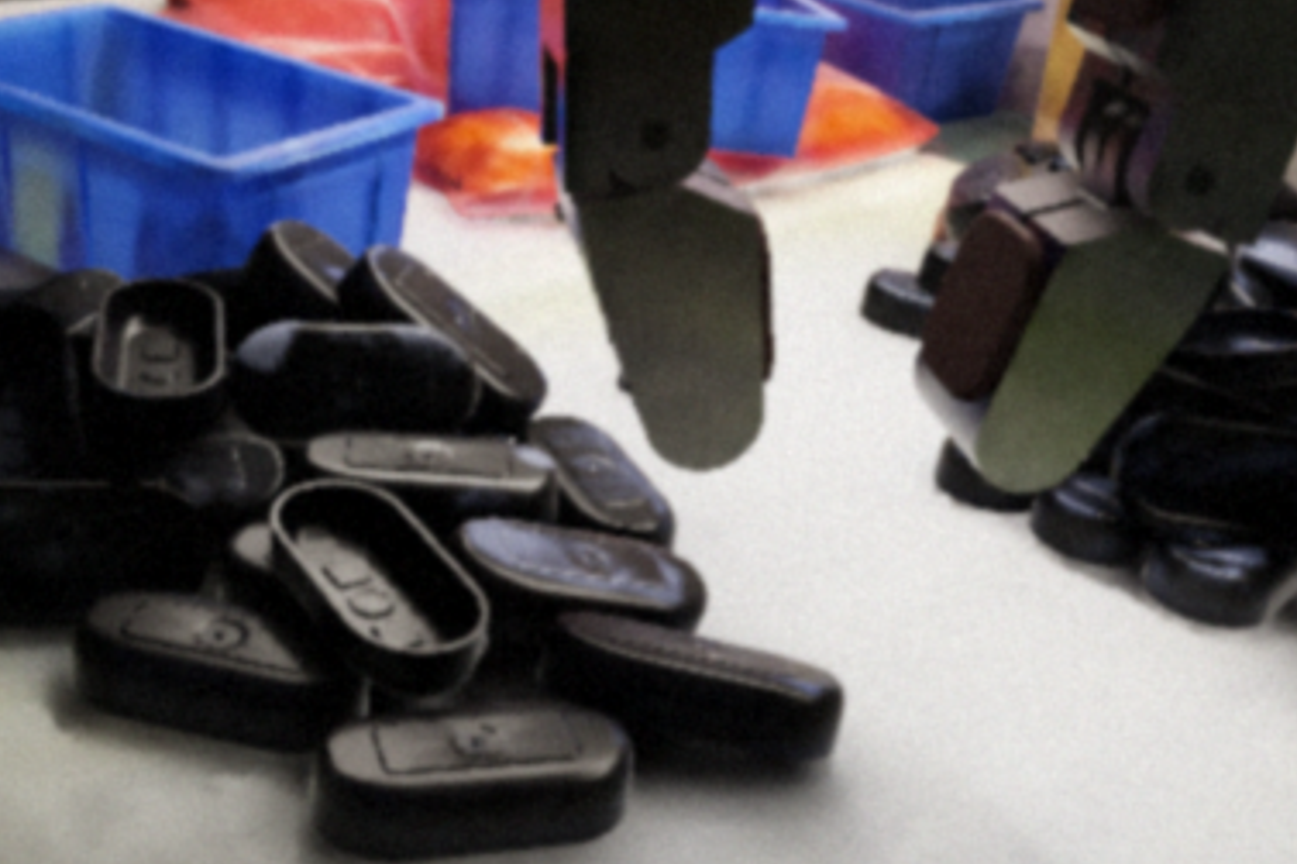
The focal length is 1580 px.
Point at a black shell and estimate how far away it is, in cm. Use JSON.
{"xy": [603, 655], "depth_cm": 28.6}
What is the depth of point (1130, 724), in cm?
31.8
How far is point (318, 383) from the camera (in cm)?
35.2
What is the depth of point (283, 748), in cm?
28.5
